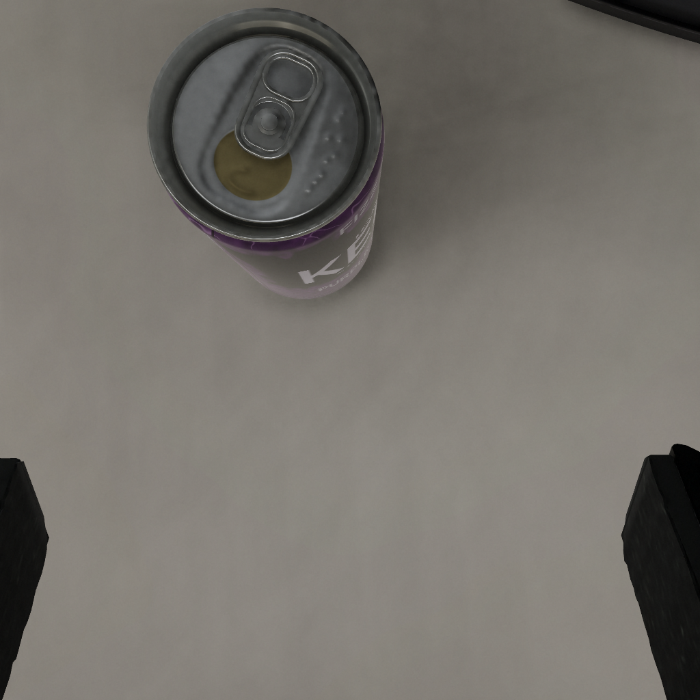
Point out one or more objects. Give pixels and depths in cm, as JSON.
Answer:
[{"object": "beverage can", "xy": [264, 106], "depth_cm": 19.5}]

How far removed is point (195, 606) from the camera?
0.340 meters

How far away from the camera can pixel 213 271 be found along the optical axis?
0.343 meters

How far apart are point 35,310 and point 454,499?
0.191 m

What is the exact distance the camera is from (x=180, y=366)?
0.343 meters

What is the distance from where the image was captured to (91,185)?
34.5cm

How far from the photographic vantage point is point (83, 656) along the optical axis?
13.40 inches

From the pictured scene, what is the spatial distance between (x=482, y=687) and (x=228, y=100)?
258 mm

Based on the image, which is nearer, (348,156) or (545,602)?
(348,156)

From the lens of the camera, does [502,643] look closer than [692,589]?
No

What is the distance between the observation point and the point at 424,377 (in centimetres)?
34.2

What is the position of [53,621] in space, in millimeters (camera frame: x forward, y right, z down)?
(341, -122, 112)

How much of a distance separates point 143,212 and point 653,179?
0.213m

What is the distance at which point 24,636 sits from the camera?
34.1cm

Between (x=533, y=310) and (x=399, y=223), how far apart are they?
0.218 ft

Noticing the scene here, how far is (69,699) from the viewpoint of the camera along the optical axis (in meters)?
0.340

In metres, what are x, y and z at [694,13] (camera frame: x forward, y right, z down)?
(0.323, 0.135, -0.132)

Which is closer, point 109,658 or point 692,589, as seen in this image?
point 692,589
